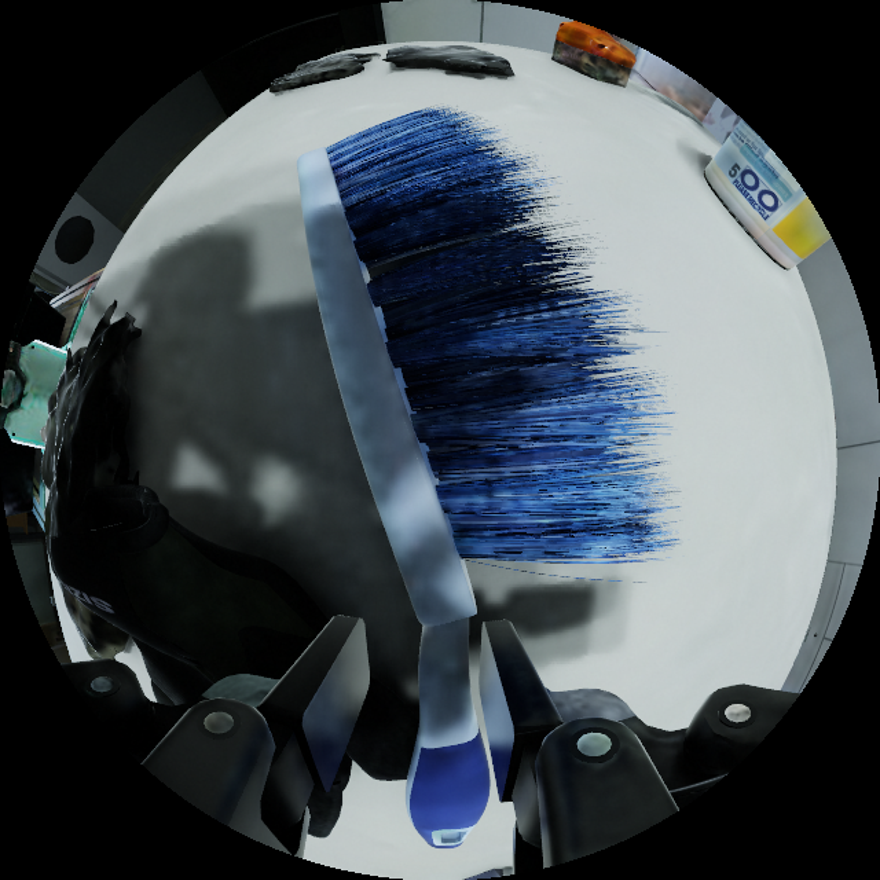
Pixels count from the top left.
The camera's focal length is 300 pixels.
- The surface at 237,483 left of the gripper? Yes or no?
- Yes
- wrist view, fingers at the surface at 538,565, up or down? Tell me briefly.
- Up.
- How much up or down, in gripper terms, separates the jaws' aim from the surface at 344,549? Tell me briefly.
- It's 2.1 centimetres up.
